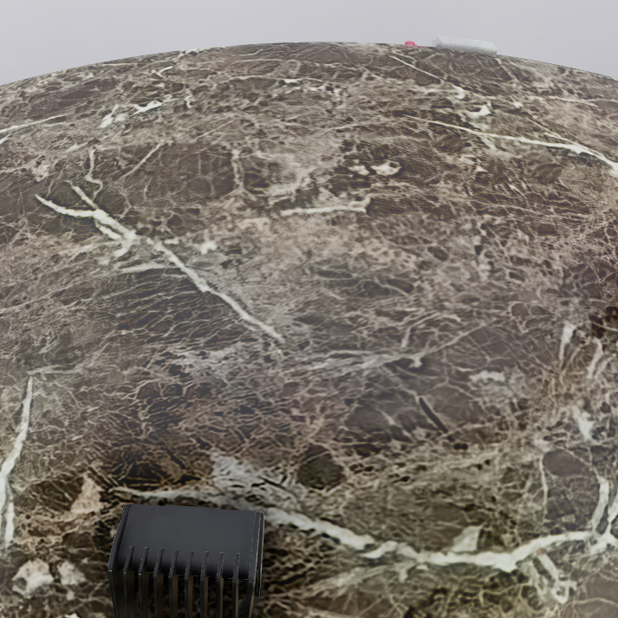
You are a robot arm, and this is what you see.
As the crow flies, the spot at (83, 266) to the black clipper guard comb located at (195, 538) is 14 centimeters.
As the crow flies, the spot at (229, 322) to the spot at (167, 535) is 9 centimeters.
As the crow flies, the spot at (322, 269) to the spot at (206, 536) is 13 centimeters.
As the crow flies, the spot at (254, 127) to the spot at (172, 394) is 18 centimeters.
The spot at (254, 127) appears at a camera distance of 30 centimeters.
